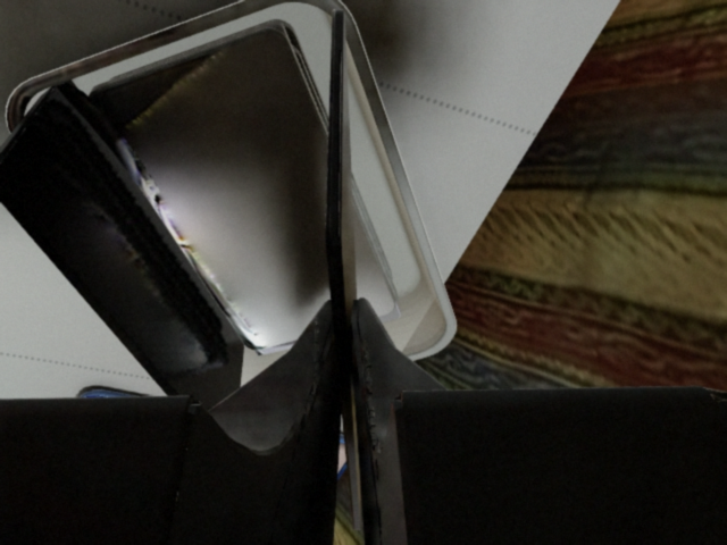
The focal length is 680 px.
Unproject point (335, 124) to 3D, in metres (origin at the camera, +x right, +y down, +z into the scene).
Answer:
(-0.005, -0.025, 0.117)

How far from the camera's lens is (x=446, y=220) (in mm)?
305

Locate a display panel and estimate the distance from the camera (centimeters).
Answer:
(339, 118), 11.4 centimeters

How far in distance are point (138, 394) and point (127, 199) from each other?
146 millimetres

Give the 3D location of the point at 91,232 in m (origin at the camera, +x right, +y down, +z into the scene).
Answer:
(-0.091, -0.013, 0.227)

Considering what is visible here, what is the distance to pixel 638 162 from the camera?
251 mm

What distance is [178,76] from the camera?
224mm

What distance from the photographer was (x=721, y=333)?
0.213 metres

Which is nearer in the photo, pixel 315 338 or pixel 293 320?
pixel 315 338

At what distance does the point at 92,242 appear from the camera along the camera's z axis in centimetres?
22.6

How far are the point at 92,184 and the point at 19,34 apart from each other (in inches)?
2.28

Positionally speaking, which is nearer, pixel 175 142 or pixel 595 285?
pixel 175 142

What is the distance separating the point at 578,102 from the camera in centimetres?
28.7

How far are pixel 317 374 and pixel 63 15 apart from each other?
0.194 meters

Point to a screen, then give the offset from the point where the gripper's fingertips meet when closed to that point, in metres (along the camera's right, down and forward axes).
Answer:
[191, 159], offset (-0.058, -0.045, 0.099)

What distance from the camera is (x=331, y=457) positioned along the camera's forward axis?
4.74 inches

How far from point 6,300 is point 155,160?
12.7cm

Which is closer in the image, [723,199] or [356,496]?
[356,496]

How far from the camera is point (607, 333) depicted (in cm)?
26.6
